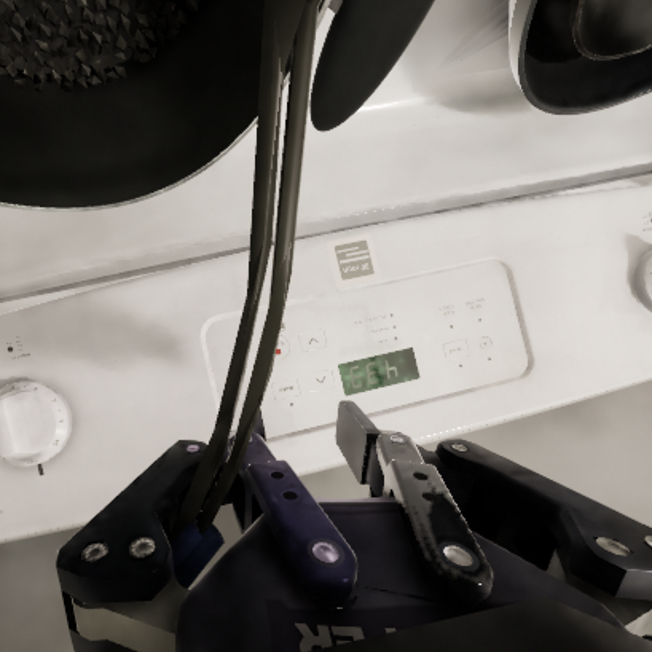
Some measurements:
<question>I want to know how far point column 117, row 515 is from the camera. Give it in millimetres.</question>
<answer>Around 69 millimetres</answer>
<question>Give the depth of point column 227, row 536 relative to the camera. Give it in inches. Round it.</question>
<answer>Around 10 inches</answer>
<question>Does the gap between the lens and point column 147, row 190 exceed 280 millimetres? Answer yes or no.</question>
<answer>No</answer>
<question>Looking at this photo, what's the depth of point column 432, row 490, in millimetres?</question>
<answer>Around 94 millimetres</answer>
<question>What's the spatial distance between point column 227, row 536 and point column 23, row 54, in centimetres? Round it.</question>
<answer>Around 35 centimetres</answer>
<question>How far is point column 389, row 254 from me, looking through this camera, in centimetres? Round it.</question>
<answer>Around 29 centimetres</answer>
